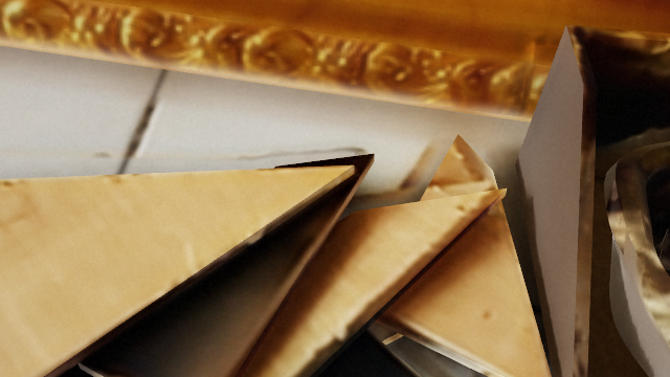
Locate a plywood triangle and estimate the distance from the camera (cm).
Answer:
(380, 250), 23.6 cm

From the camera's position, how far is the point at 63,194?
0.24m

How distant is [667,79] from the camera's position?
0.24 m

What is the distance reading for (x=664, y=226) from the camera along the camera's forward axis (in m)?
0.23

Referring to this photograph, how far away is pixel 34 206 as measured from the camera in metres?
0.24

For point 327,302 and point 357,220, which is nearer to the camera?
point 327,302

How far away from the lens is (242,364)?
8.02 inches

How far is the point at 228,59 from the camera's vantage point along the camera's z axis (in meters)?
0.26

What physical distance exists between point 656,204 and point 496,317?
6.2 cm

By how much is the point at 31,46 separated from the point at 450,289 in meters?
0.17

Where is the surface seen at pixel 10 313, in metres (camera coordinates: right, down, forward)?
(-0.092, 0.035, 0.212)

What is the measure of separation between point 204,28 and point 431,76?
0.08 m

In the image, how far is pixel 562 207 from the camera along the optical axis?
22.5 centimetres

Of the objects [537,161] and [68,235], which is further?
[537,161]

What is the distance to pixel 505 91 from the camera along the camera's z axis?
26.0 centimetres

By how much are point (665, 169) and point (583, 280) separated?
0.04m

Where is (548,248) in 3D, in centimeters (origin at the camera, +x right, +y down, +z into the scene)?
(6.7, 1.9, 23.7)
